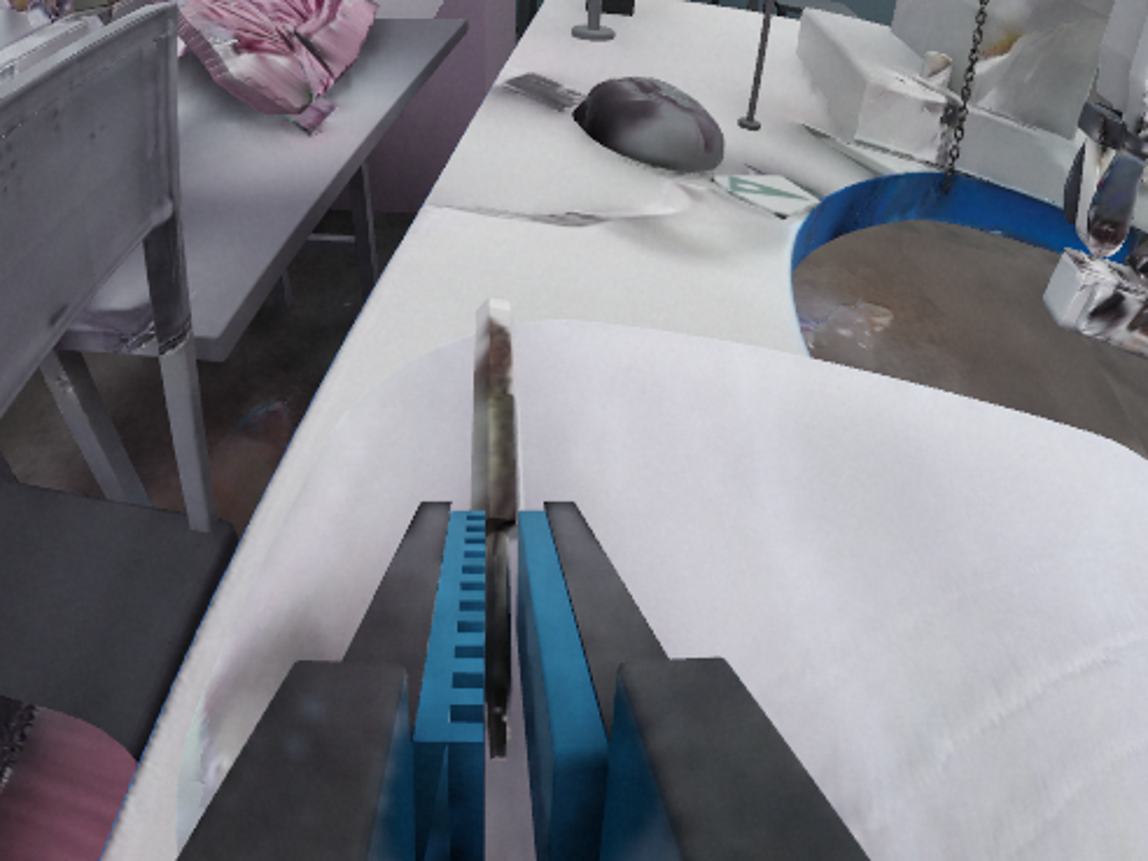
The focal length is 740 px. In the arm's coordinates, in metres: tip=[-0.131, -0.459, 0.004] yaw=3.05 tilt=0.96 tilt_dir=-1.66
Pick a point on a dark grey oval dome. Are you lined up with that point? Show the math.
Dark grey oval dome: pixel (628, 108)
Where the gripper would land if lowered straight down: (495, 659)
Gap right in the picture ~ 0.079 m
Gap up in the picture ~ 0.357 m
Picture right, in the arm's axes = (cos(yaw), sin(yaw)) = (cos(3.05), sin(3.05)) = (-0.996, 0.091)
Picture up, in the arm's axes = (-sin(yaw), cos(yaw)) = (-0.091, -0.996)
Move = gap right * picture right + gap up * picture up = 0.079 * (-0.996, 0.091) + 0.357 * (-0.091, -0.996) = (-0.111, -0.348) m
Target = tip + move = (-0.131, -0.459) + (-0.111, -0.348) = (-0.242, -0.807) m
Length of the move = sqrt((-0.111)**2 + (-0.348)**2) = 0.365 m
Lined up (within 0.02 m)? 0.365 >= 0.02, so no
